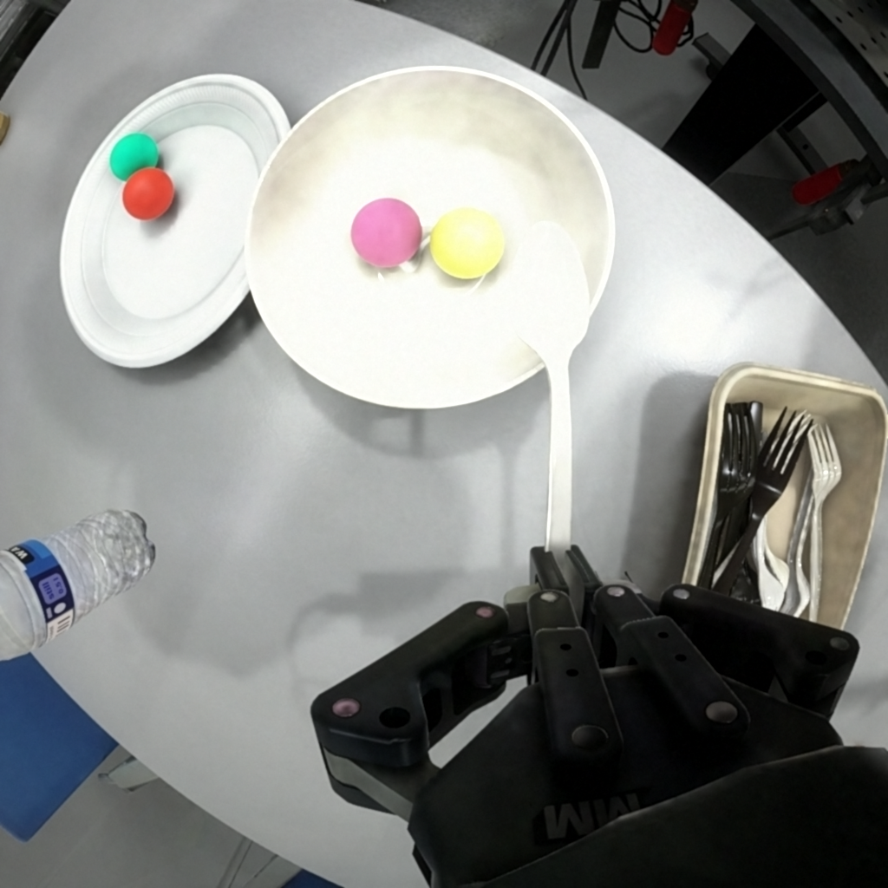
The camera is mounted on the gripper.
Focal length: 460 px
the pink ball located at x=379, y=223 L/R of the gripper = Left
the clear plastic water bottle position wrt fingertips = Left: 11 inches, down: 2 inches and forward: 1 inch
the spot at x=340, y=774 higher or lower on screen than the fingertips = Lower
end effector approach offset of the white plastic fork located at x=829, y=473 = 3 inches
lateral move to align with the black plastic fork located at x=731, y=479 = Right: 5 inches
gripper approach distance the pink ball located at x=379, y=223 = 3 inches
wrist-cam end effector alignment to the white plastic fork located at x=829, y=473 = Right: 8 inches and up: 1 inch
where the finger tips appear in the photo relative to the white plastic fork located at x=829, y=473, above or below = Below
